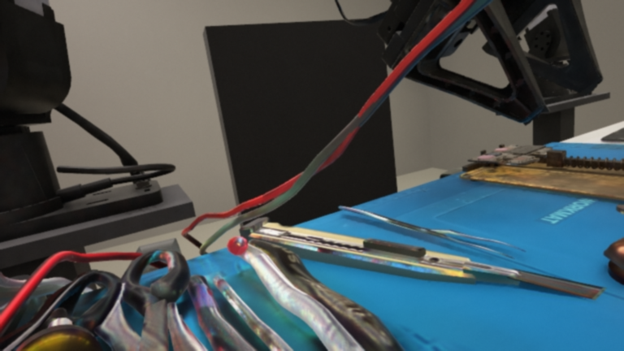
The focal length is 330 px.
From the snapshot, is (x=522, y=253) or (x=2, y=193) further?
(x=2, y=193)

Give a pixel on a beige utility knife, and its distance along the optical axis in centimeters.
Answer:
(392, 260), 14.5 centimeters

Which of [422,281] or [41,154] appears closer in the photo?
[422,281]

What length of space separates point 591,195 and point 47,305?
0.889 feet

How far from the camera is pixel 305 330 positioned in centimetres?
11.6

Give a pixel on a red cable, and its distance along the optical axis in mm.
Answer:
[385, 87], 88 mm

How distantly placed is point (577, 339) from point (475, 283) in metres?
0.036

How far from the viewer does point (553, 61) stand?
0.625m

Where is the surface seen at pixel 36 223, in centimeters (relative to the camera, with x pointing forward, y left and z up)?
(22.5, 18.7, -3.2)

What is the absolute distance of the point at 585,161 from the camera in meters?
0.226

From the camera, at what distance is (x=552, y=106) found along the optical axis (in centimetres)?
57.5

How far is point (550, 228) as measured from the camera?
0.165m

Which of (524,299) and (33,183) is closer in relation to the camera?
(524,299)

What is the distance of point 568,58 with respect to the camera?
634 mm

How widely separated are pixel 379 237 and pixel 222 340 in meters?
0.102

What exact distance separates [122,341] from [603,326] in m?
0.150

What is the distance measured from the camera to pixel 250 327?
0.121 m

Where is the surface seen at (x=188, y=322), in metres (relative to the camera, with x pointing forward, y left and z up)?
(0.130, 0.048, -0.058)

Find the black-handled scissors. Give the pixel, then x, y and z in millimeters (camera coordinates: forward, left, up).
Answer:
[119,334], at (112, 65, -54)

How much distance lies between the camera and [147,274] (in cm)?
17.8
